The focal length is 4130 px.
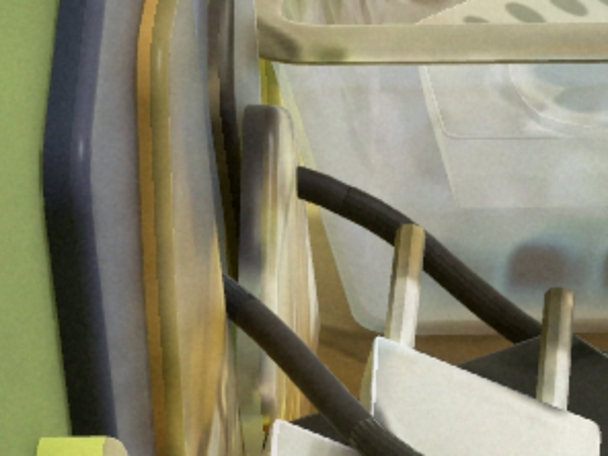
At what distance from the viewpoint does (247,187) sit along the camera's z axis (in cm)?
57.2

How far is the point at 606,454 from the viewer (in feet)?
1.831

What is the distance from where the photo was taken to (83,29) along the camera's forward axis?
0.457m

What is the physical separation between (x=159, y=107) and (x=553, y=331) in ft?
0.287

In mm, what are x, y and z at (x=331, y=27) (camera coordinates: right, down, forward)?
(4, -30, 613)

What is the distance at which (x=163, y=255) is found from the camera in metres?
0.488

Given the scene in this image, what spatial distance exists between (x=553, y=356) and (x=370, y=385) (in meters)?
0.027

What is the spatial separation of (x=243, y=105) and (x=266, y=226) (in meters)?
0.021

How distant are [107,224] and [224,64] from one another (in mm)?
110

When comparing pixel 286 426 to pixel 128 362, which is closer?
pixel 128 362

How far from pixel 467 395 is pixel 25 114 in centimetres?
11.8

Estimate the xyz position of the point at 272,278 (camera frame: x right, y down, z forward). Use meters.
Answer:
(-0.004, 0.007, 0.569)

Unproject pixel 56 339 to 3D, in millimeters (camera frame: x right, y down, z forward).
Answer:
(-27, 12, 456)

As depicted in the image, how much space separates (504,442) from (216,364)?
0.039 meters

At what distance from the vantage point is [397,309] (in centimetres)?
54.8

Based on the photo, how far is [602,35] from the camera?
606 mm

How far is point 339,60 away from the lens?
0.608 meters

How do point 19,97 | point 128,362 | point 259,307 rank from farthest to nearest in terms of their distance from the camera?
1. point 259,307
2. point 128,362
3. point 19,97

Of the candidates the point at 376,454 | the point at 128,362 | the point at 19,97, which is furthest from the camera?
the point at 376,454

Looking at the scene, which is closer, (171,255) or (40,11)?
(40,11)

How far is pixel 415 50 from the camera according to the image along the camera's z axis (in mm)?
607

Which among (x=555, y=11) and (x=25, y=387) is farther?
(x=555, y=11)

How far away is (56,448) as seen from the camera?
438mm
